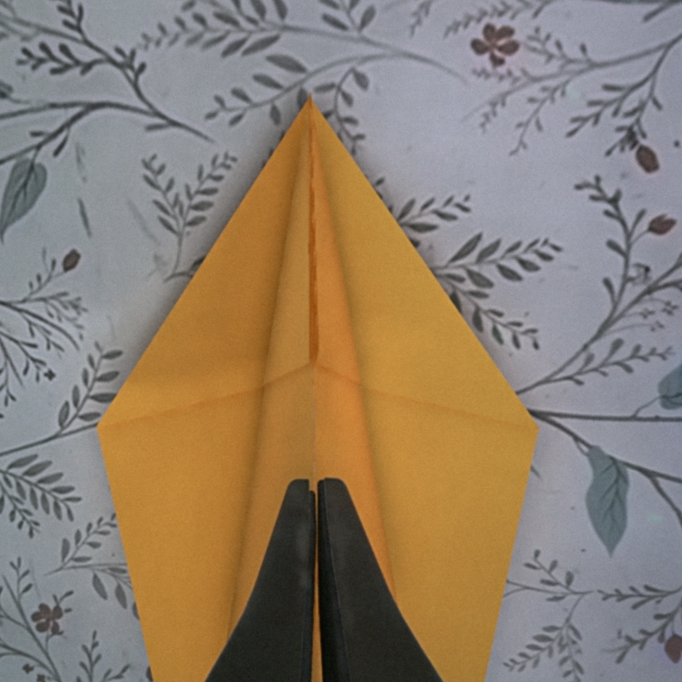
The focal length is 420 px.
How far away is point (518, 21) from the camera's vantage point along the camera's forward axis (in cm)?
14.5

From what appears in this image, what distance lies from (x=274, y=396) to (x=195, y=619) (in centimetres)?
7.7

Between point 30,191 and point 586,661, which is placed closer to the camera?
point 30,191

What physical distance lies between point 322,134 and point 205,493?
0.13m

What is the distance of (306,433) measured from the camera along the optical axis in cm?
11.4

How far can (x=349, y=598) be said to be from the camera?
6.5cm

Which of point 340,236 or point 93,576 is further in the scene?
point 93,576

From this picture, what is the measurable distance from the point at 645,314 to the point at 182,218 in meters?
0.17

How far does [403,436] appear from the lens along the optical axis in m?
0.14

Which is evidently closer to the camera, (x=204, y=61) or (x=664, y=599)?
(x=204, y=61)

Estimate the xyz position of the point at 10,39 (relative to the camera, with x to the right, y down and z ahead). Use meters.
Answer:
(-0.122, -0.111, 0.131)

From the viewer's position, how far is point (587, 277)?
15.9cm

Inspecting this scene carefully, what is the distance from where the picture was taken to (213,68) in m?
0.14

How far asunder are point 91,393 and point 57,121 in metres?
0.10

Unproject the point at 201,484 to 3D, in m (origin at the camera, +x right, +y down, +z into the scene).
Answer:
(-0.047, 0.046, 0.137)

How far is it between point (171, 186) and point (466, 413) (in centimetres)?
12.9

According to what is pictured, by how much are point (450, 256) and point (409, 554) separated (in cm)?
10.1

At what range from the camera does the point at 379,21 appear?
0.14 metres

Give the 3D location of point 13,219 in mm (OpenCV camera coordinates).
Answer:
(-124, -46, 140)

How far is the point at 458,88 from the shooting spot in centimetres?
14.6

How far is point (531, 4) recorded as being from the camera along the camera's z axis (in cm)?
14.4
